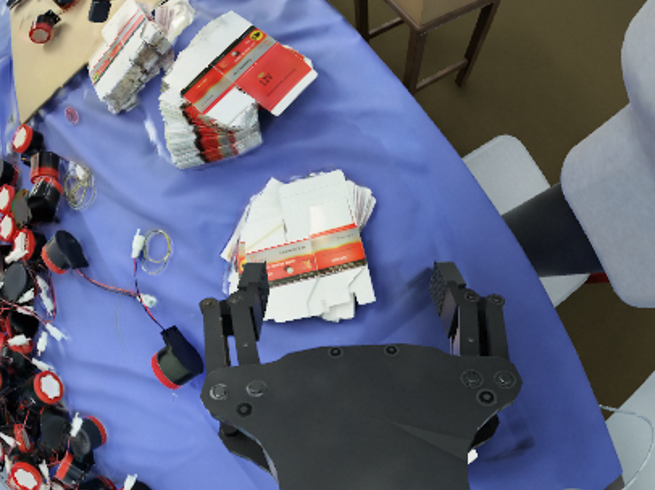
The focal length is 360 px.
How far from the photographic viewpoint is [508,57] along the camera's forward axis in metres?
1.17

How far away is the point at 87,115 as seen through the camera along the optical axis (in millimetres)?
491

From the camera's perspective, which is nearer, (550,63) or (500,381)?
(500,381)

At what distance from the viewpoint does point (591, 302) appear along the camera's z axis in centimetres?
104.7

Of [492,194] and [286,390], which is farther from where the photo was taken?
[492,194]

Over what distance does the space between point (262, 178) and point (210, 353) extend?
0.36 m

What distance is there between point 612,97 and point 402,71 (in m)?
0.93

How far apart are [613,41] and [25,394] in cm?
226.6

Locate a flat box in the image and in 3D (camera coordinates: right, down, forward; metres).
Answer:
(296, 274), at (-0.035, 0.034, 0.406)

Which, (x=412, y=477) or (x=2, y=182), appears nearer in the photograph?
(x=412, y=477)

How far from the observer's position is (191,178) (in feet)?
1.49

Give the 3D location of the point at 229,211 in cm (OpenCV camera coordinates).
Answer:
(-12.2, -4.0, 44.3)

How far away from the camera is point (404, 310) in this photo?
40.7cm

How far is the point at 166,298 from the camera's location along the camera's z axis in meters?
0.44

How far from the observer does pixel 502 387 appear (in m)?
0.09

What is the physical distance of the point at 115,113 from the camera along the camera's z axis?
483 millimetres

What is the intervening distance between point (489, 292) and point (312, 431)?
37.1 centimetres

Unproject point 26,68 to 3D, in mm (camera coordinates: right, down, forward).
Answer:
(-639, -354, 513)
